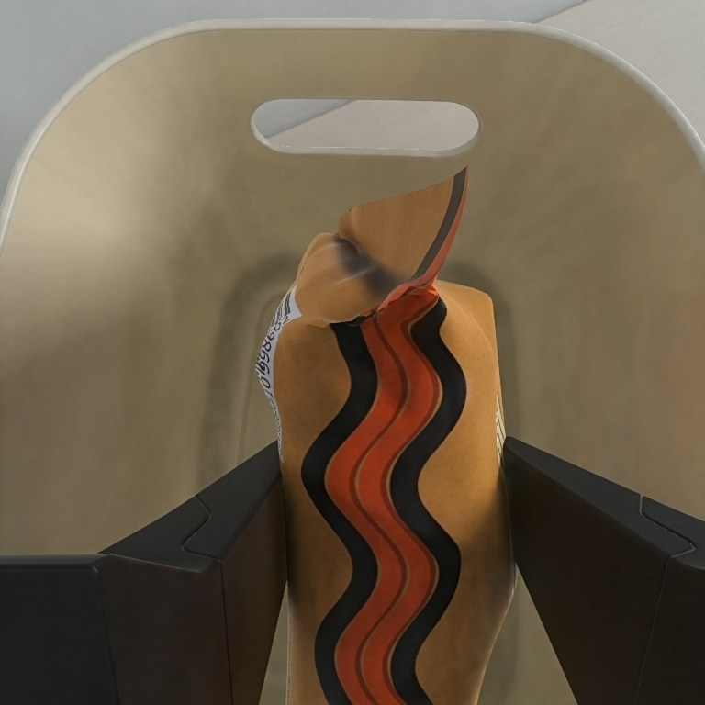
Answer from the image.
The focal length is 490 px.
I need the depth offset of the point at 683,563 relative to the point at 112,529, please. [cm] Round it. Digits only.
-12

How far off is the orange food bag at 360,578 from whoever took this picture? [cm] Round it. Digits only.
7

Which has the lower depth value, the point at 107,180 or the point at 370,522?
point at 370,522

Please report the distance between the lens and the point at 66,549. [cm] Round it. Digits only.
15

